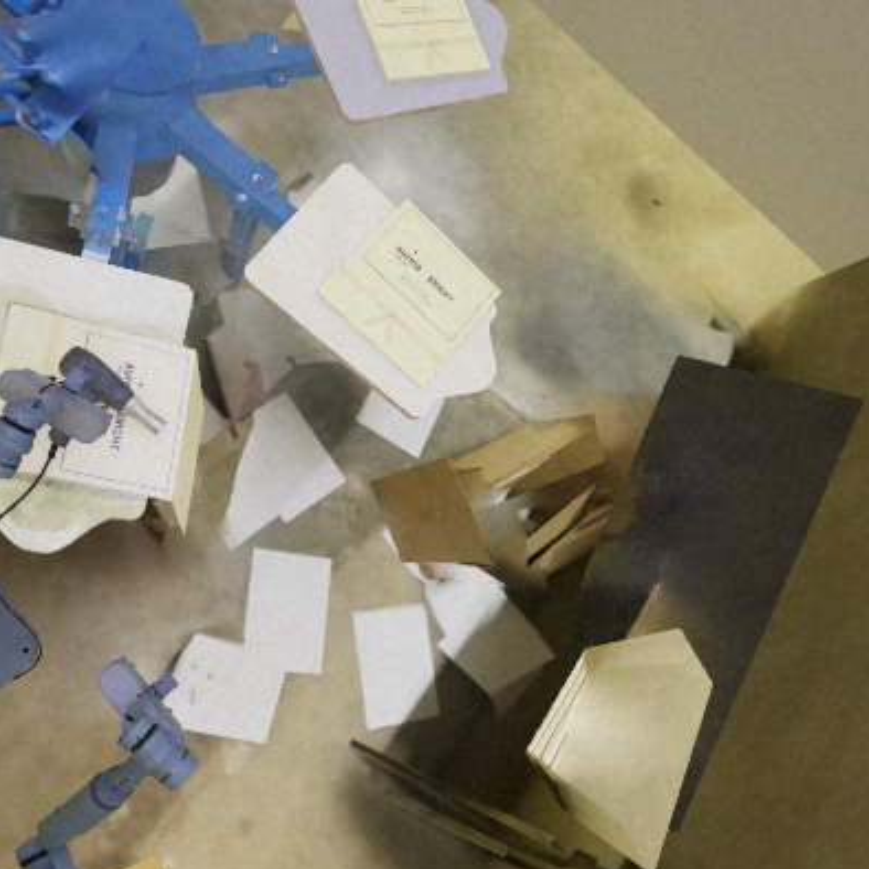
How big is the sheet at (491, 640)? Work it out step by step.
Real size ≈ 27.5 cm
Edges: (471, 617), (524, 676)
Apparent size = √((524 − 471)² + (676 − 617)²) = 79 px
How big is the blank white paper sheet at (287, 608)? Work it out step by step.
Real size ≈ 32.7 cm
Edges: (282, 661), (293, 554)
Apparent size = √((293 − 282)² + (661 − 554)²) = 108 px
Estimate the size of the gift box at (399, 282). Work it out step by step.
Real size ≈ 29.4 cm
Edges: (361, 246), (459, 341)
Apparent size = √((459 − 361)² + (341 − 246)²) = 136 px
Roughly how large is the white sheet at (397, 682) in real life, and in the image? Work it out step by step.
Real size ≈ 34.9 cm
Edges: (389, 611), (403, 722)
Apparent size = √((403 − 389)² + (722 − 611)²) = 112 px
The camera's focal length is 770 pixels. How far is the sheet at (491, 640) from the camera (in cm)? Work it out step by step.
Distance = focal length × real size / apparent size = 770 × 27.5 / 79 = 268.0 cm
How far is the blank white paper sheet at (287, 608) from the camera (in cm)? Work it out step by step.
Distance = focal length × real size / apparent size = 770 × 32.7 / 108 = 233.1 cm
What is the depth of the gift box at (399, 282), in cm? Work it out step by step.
Distance = focal length × real size / apparent size = 770 × 29.4 / 136 = 166.5 cm
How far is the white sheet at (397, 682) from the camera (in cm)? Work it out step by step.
Distance = focal length × real size / apparent size = 770 × 34.9 / 112 = 239.9 cm
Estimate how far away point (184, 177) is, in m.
2.581
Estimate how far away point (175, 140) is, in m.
1.601
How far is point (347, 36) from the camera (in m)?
1.779
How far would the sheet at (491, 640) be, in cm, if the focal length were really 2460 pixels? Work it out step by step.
Distance = focal length × real size / apparent size = 2460 × 27.5 / 79 = 856.3 cm
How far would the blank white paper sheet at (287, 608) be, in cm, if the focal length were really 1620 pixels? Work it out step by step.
Distance = focal length × real size / apparent size = 1620 × 32.7 / 108 = 490.5 cm
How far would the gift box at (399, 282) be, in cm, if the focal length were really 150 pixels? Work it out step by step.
Distance = focal length × real size / apparent size = 150 × 29.4 / 136 = 32.4 cm
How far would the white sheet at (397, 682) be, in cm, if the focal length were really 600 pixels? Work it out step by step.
Distance = focal length × real size / apparent size = 600 × 34.9 / 112 = 187.0 cm
